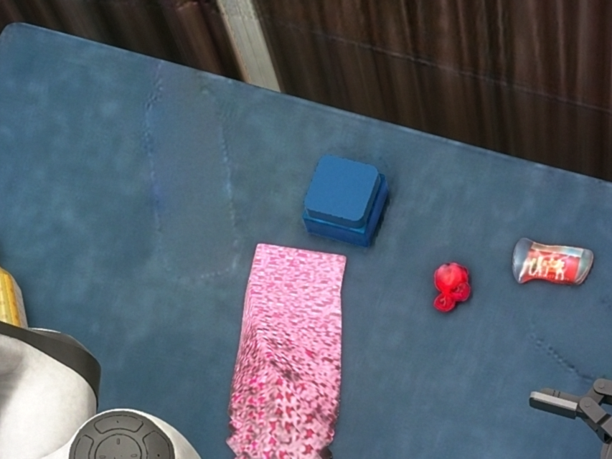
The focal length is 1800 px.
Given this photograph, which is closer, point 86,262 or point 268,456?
point 268,456

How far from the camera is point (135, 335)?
1675 millimetres

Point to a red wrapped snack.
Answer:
(539,257)

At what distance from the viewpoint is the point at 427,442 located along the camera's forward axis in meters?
1.592

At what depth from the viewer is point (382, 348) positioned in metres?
1.635

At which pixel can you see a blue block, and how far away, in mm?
(346,209), 1639 mm

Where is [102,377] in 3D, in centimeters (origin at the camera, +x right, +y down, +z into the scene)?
(-18.8, 13.7, 166.2)

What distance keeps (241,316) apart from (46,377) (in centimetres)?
39.4

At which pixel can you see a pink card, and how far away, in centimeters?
(270, 251), 168.8 centimeters

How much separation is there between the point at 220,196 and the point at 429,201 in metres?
0.200

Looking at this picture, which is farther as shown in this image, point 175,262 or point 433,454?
point 175,262

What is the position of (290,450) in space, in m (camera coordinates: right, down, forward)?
(-0.014, 0.197, 1.605)

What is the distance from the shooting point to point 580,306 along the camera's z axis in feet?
5.332

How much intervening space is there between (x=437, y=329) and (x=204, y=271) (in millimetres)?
228

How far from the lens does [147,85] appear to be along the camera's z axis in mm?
1785

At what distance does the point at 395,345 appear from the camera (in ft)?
5.363

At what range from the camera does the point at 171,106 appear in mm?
1772

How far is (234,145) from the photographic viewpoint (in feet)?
5.721

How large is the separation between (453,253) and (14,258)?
0.420 m
